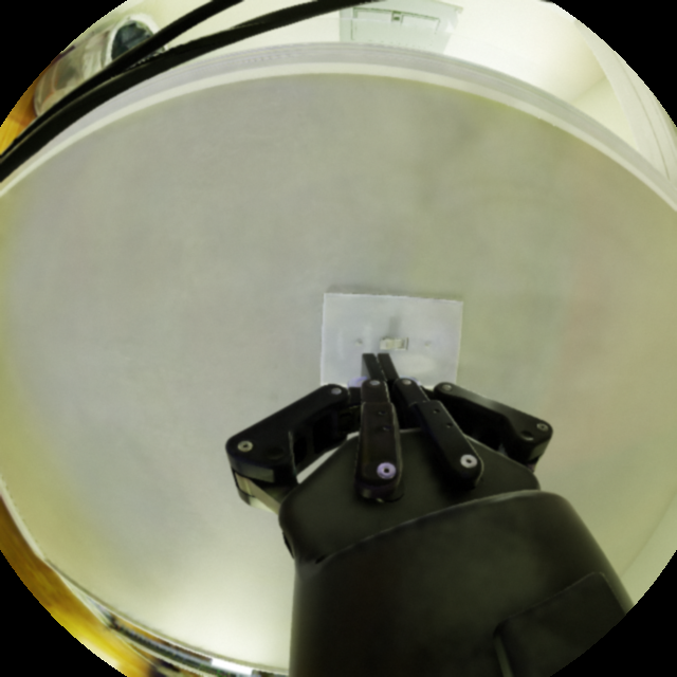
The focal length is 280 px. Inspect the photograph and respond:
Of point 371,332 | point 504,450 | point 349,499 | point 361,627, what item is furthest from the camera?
point 371,332

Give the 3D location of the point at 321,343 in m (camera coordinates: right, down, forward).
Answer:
(-0.015, 0.004, 0.236)

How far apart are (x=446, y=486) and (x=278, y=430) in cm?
5.8

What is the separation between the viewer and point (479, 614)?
18 mm

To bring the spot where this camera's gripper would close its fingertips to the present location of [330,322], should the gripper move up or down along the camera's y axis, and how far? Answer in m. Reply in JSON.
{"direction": "up", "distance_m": 0.033}

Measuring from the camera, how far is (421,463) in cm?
7.8

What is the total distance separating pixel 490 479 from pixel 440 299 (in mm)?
184

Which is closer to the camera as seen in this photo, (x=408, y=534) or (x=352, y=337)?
(x=408, y=534)

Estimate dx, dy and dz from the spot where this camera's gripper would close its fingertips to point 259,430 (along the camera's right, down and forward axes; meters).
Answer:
(-0.050, 0.013, -0.081)

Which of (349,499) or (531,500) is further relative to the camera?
(349,499)

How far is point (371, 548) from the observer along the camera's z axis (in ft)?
0.114

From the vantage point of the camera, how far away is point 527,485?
0.063 metres

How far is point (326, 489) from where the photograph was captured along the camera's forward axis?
2.71 inches

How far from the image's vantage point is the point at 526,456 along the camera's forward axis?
0.256 ft

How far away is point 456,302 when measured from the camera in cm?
22.9

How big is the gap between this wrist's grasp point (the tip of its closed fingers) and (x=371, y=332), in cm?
6.7

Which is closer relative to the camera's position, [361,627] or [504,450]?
[361,627]

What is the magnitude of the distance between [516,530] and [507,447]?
2.74 inches

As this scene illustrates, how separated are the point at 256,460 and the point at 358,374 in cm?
16.5

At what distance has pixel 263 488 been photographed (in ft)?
0.244

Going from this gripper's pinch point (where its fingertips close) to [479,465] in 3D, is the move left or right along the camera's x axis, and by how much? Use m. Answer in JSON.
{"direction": "right", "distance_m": 0.018}

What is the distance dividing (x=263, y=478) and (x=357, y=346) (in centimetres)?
16.7

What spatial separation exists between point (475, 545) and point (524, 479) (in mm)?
56

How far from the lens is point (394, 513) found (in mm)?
61

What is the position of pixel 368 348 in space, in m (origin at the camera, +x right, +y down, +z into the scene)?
(0.026, 0.009, 0.234)

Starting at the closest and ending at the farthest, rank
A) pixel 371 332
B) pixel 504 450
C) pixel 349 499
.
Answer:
1. pixel 349 499
2. pixel 504 450
3. pixel 371 332

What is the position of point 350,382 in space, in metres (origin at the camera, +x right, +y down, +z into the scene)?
(0.006, 0.022, 0.135)
